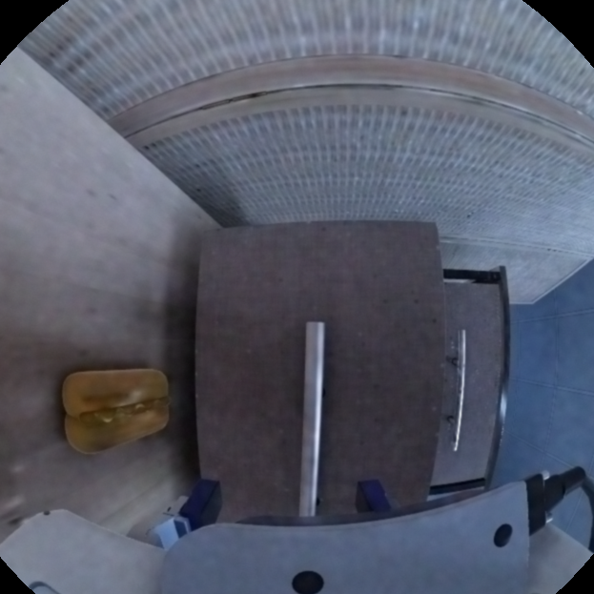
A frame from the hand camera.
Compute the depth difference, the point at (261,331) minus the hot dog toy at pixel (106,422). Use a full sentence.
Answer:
Along the optical axis, the point at (261,331) is offset behind the hot dog toy at pixel (106,422) by 85 mm.
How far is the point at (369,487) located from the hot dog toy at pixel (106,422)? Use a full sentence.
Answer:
The distance separating the point at (369,487) and the hot dog toy at pixel (106,422) is roughly 153 mm.
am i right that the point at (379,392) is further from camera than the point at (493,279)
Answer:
No.
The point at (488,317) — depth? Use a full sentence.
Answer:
Relative to the camera, the point at (488,317) sits at a depth of 371 mm.
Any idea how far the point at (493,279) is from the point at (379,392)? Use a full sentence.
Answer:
In the real scene, the point at (493,279) and the point at (379,392) are separated by 370 mm, point to point.
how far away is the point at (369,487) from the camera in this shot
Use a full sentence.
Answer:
The distance from the camera to the point at (369,487) is 107 mm.
